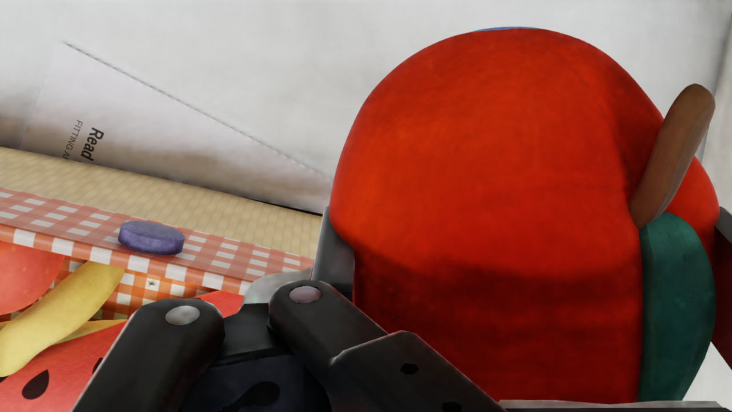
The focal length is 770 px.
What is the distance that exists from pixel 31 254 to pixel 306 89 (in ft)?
0.381

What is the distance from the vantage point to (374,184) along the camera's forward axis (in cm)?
13.9

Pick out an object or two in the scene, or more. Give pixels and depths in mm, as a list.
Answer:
- paper sheet [80, 105]: 299 mm

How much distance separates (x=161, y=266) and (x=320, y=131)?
107 millimetres

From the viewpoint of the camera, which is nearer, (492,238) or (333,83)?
(492,238)

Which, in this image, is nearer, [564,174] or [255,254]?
[564,174]

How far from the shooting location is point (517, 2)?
282mm

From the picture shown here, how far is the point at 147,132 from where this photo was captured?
0.303 meters

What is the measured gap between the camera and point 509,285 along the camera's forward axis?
122 millimetres

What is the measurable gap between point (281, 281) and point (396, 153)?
3.1 cm

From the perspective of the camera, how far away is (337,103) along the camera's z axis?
30.0cm

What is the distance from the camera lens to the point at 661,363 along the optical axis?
0.126 metres

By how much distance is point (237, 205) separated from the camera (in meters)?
0.301

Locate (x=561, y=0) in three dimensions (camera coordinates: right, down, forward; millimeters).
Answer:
(72, -75, 281)

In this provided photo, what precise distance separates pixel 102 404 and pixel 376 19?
8.44 inches

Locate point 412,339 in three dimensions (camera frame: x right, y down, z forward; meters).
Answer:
(0.006, 0.018, 0.102)

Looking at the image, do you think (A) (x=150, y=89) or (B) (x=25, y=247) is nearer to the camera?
(B) (x=25, y=247)

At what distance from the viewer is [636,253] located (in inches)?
5.08
